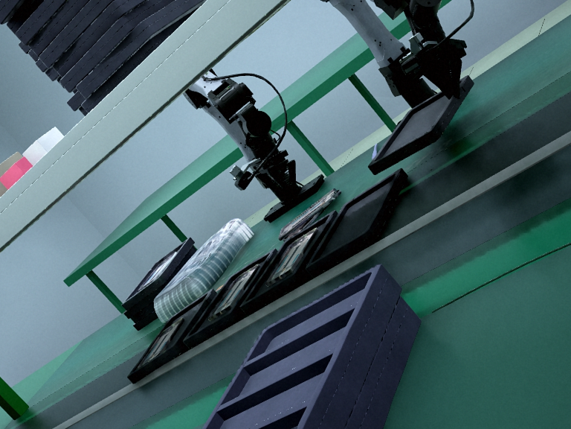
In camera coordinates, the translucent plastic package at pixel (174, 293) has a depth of 2.12 metres.
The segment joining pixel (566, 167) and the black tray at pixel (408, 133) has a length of 0.56 metres.
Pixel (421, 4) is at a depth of 1.57 metres.
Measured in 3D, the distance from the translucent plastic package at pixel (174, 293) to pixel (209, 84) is 0.53 metres.
